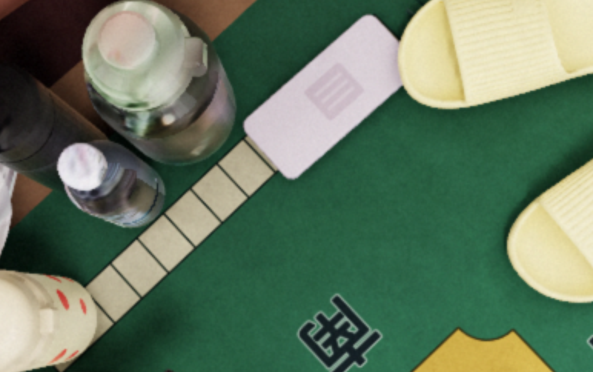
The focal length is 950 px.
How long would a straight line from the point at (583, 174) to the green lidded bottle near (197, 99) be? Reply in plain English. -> Around 32.0 centimetres.
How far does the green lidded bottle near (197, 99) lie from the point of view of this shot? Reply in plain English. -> Roughly 67.3 centimetres from the viewpoint.
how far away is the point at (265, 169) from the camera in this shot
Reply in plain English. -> The depth is 82.9 centimetres.
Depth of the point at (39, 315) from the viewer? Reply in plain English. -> Estimated at 66.0 centimetres.
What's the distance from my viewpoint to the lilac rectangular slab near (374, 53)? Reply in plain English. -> I'd say 82.9 centimetres.
